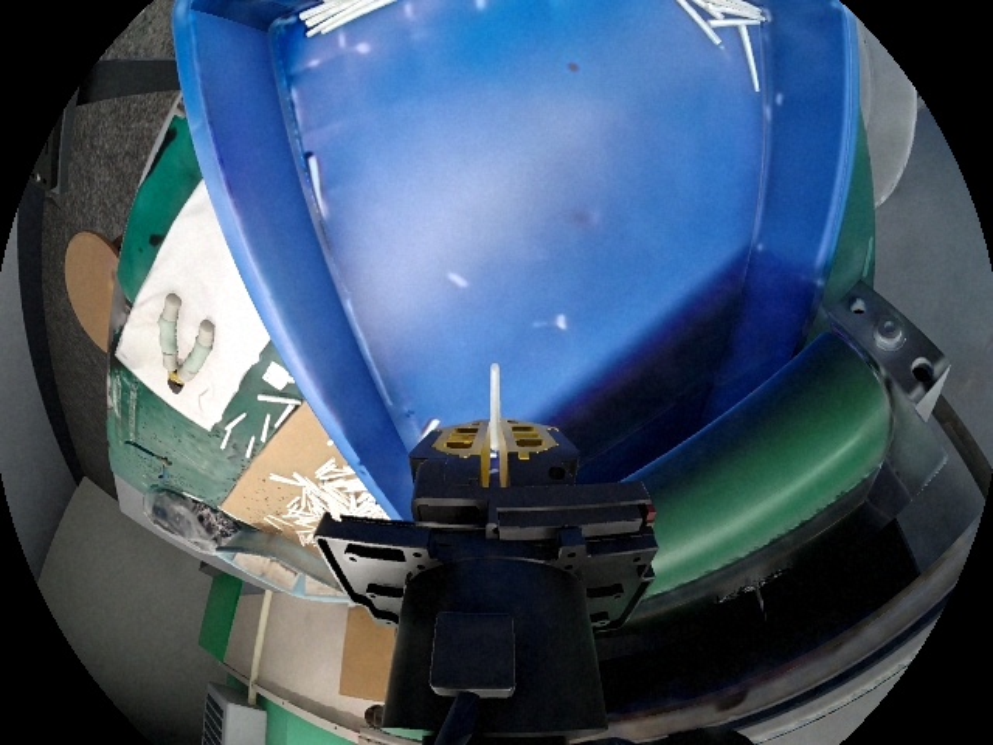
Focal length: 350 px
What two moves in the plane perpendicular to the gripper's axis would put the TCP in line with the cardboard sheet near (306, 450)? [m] 0.218 left, then 0.129 down
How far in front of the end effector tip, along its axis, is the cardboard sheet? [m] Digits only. 0.129
